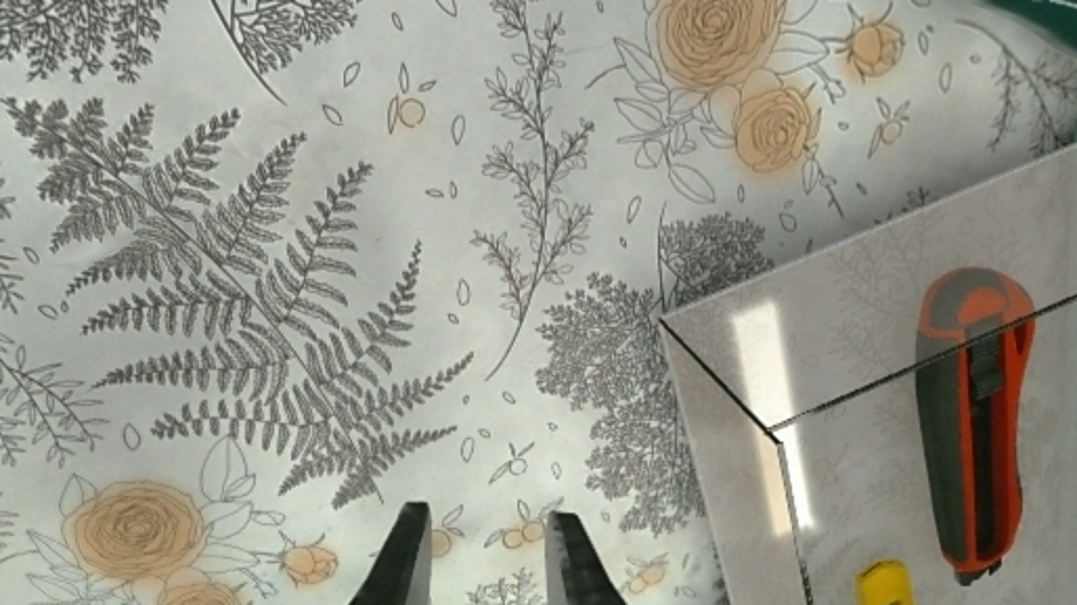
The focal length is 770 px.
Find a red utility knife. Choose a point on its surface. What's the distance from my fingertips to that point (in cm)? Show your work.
Where the fingertips would meet: pixel (489, 562), depth: about 16.3 cm
Red utility knife: pixel (983, 430), depth: about 29.3 cm
Ahead = object depth - fingertip depth = 29.3 - 16.3 = 13.0 cm
Right of the fingertips: about 18.9 cm
Down from the fingertips: about 0.1 cm
Straight-line distance = sqrt(ahead^2 + right^2 + down^2) = sqrt(13.0^2 + 18.9^2 + 0.1^2) = 22.9 cm
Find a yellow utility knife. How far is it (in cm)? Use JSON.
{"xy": [891, 593], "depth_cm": 32.1}
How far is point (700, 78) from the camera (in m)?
0.23
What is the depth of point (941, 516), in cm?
30.7
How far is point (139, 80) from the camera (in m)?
0.19
